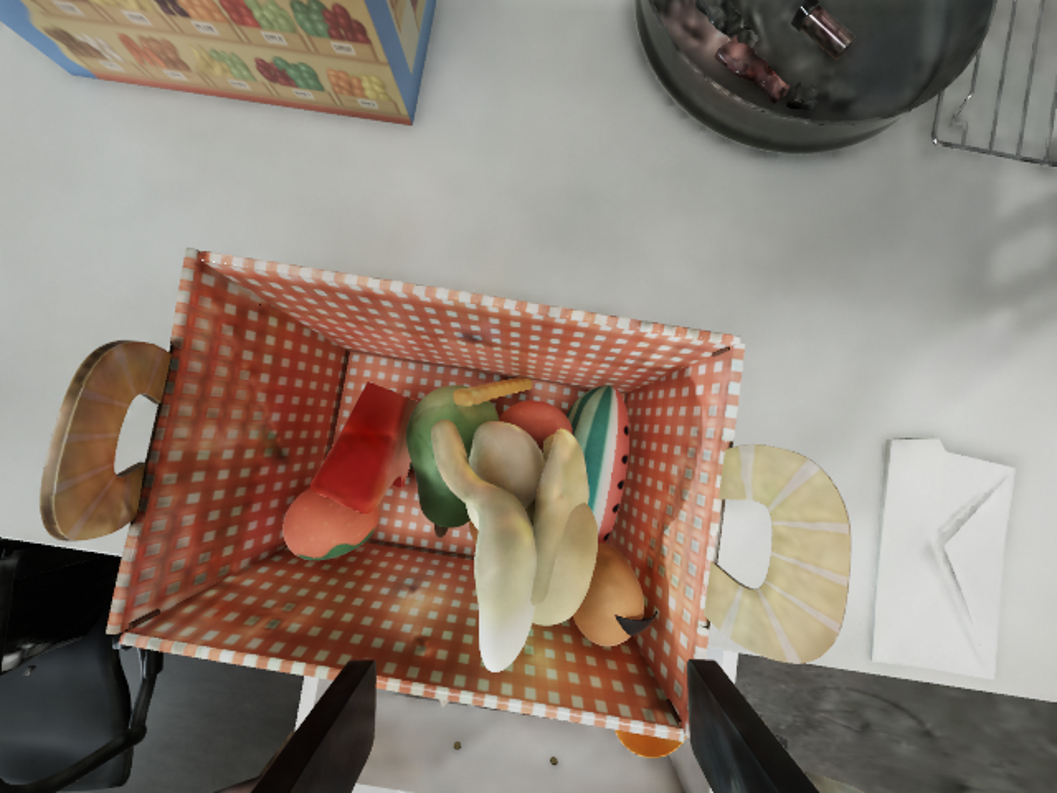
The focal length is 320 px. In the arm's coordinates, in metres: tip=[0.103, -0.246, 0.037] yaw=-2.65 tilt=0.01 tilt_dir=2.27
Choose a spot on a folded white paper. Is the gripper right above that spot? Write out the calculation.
Folded white paper: at (965, 569)
Spot straight below the gripper: (530, 587)
Offset right in the image ≈ 0.314 m
Offset up in the image ≈ -0.041 m (as if seen from straight overhead; perspective puts the point's pixel above the landing spot)
Image right, in the arm's axes = (cos(yaw), sin(yaw)) = (cos(-2.65), sin(-2.65)) = (-0.882, -0.472)
Image up, in the arm's axes = (-sin(yaw), cos(yaw)) = (0.472, -0.882)
Move = offset right · image right + offset up · image up = 0.314 · (-0.882, -0.472) + (-0.041) · (0.472, -0.882) = (-0.296, -0.112) m
New position = tip + move = (0.103, -0.246) + (-0.296, -0.112) = (-0.193, -0.358) m
Length of the move = √((-0.296)² + (-0.112)²) = 0.316 m
Lined up (within 0.02 m)? 0.316 ≥ 0.02, so no
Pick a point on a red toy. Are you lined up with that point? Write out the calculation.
Red toy: at (372, 420)
Spot straight below the gripper: (530, 587)
Offset right in the image ≈ -0.087 m
Offset up in the image ≈ 0.068 m
Image right, in the arm's axes = (cos(yaw), sin(yaw)) = (cos(-2.65), sin(-2.65)) = (-0.882, -0.472)
Image up, in the arm's axes = (-sin(yaw), cos(yaw)) = (0.472, -0.882)
Move = offset right · image right + offset up · image up = -0.087 · (-0.882, -0.472) + 0.068 · (0.472, -0.882) = (0.109, -0.019) m
New position = tip + move = (0.103, -0.246) + (0.109, -0.019) = (0.212, -0.265) m
Length of the move = √(0.109² + (-0.019)²) = 0.111 m
Lined up (within 0.02 m)? 0.111 ≥ 0.02, so no
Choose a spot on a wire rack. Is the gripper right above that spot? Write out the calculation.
Wire rack: at (933, 137)
Spot straight below the gripper: (530, 587)
Offset right in the image ≈ 0.313 m
Offset up in the image ≈ 0.283 m
Image right, in the arm's axes = (cos(yaw), sin(yaw)) = (cos(-2.65), sin(-2.65)) = (-0.882, -0.472)
Image up, in the arm's axes = (-sin(yaw), cos(yaw)) = (0.472, -0.882)
Move = offset right · image right + offset up · image up = 0.313 · (-0.882, -0.472) + 0.283 · (0.472, -0.882) = (-0.142, -0.397) m
New position = tip + move = (0.103, -0.246) + (-0.142, -0.397) = (-0.039, -0.643) m
Length of the move = √((-0.142)² + (-0.397)²) = 0.422 m
Lined up (within 0.02 m)? 0.422 ≥ 0.02, so no
